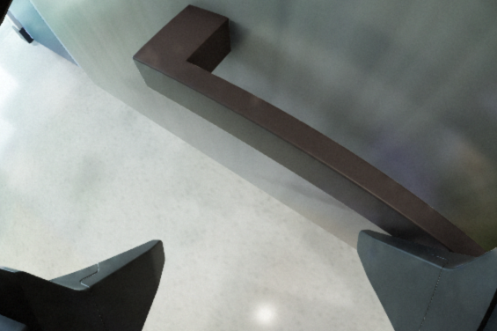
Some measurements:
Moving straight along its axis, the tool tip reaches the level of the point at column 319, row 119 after 1.1 inches.
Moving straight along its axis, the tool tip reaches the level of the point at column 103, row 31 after 3.7 inches.
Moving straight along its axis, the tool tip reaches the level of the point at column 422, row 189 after 0.4 inches.
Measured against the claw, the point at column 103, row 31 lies left.
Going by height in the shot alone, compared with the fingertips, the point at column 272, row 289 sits lower.
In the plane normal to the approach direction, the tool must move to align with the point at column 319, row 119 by 1.1 inches right and 2.1 inches up.
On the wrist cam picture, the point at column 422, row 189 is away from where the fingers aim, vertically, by 0.9 inches up.
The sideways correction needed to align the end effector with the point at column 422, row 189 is 3.3 inches right.
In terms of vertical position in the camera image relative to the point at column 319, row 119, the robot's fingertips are further down.
